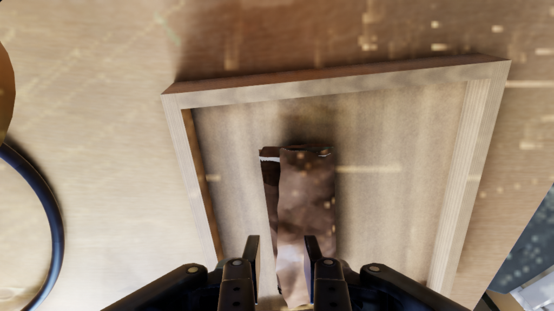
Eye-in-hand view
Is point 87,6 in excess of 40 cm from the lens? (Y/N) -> N
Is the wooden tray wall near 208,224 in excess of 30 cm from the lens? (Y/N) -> N
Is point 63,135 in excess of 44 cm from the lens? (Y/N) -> N
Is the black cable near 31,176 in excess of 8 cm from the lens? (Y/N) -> Y
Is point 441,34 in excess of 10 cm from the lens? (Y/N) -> Y
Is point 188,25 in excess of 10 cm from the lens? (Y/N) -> Y
